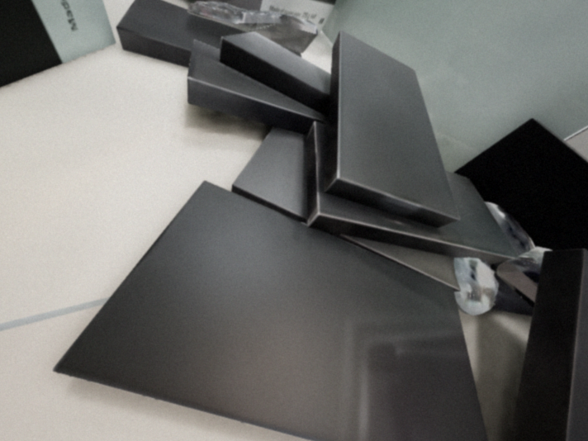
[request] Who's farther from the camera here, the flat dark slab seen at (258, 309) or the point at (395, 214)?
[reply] The point at (395, 214).
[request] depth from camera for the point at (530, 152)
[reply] About 17.0 cm.
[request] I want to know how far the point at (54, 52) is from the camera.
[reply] About 13.8 cm.
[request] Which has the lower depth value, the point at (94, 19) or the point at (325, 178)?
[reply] The point at (325, 178).
